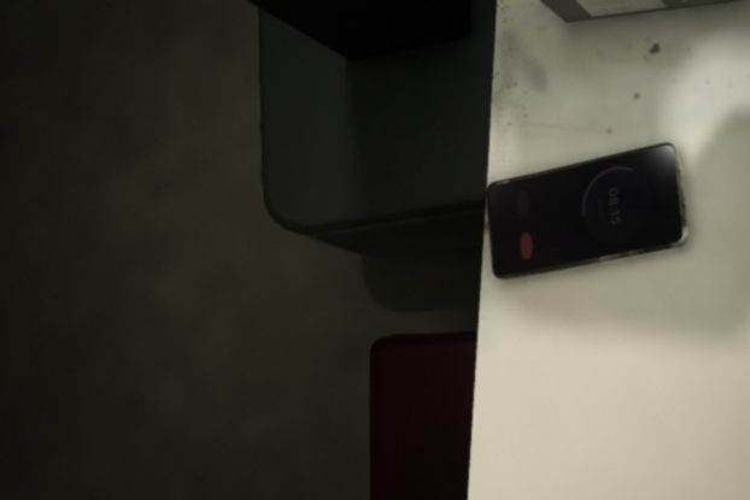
<question>Figure out the length of the phone. Answer in centimetres. Number only.</question>
<answer>16.8</answer>
<question>Can the hand, opened 20 centimeters, get around the phone?</question>
<answer>Yes.</answer>
